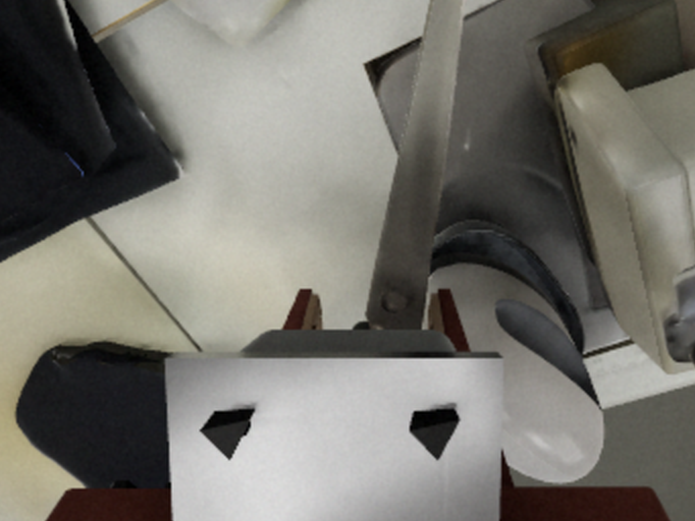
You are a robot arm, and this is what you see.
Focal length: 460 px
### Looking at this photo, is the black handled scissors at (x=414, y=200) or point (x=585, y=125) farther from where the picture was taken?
point (x=585, y=125)

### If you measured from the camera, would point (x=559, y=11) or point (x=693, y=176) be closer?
point (x=693, y=176)

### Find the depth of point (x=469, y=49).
about 21.7 centimeters

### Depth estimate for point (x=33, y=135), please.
about 21.0 centimeters

